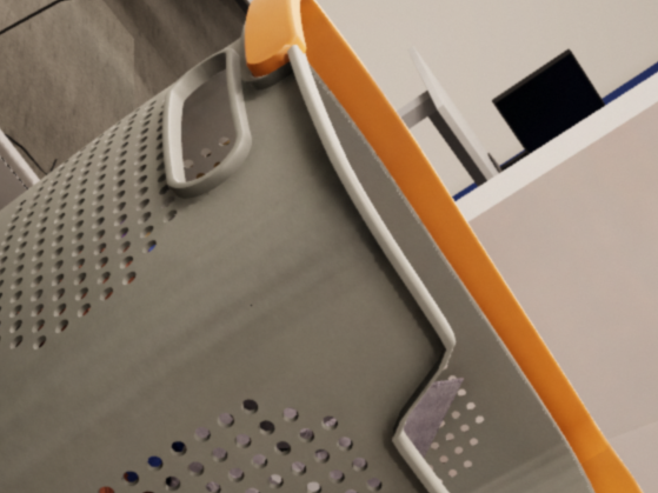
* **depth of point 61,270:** 23 in.
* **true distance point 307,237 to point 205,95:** 9 in.
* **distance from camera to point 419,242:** 31 in.
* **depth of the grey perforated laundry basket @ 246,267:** 20 in.
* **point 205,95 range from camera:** 28 in.
